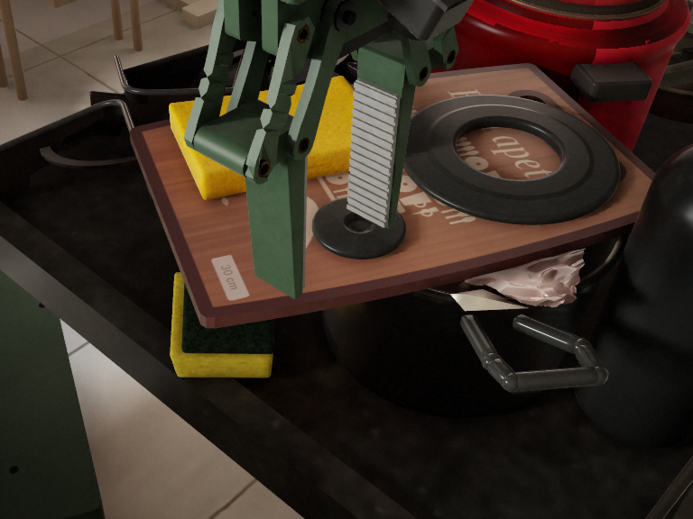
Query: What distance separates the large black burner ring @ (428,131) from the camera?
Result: 55.3 centimetres.
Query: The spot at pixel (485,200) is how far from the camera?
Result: 50.2 centimetres.
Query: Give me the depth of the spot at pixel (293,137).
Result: 29.5 centimetres.
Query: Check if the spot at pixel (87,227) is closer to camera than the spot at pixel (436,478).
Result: No.
